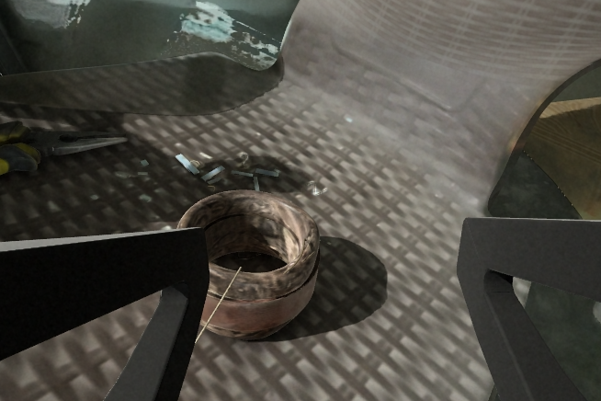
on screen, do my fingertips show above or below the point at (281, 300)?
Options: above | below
above

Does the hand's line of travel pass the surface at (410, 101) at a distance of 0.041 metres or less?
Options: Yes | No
No

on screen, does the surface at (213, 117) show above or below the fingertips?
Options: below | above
above

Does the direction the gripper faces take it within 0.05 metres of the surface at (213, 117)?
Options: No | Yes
No

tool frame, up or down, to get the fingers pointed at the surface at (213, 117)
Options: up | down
down

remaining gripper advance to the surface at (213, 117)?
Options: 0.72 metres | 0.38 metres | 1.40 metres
0.38 metres

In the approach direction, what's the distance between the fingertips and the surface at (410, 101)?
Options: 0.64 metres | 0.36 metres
0.36 metres

